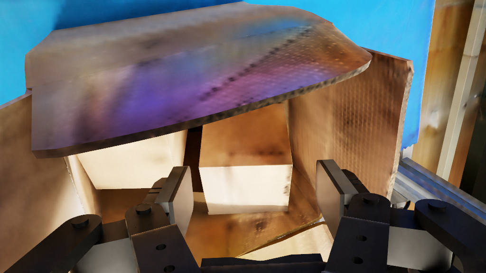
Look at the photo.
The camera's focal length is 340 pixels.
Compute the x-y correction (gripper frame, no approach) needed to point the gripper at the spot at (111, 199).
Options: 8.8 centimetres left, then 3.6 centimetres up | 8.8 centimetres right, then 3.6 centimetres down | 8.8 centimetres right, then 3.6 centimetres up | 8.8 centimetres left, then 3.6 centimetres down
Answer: 8.8 centimetres left, then 3.6 centimetres down
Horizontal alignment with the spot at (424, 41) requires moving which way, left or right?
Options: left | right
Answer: right
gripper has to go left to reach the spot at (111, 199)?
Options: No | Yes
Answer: Yes
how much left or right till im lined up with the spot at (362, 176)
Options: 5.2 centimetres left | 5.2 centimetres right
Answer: 5.2 centimetres right
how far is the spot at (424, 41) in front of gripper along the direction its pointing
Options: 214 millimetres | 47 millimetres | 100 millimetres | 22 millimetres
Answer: 214 millimetres
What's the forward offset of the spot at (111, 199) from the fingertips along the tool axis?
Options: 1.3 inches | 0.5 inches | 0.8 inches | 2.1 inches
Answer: 2.1 inches
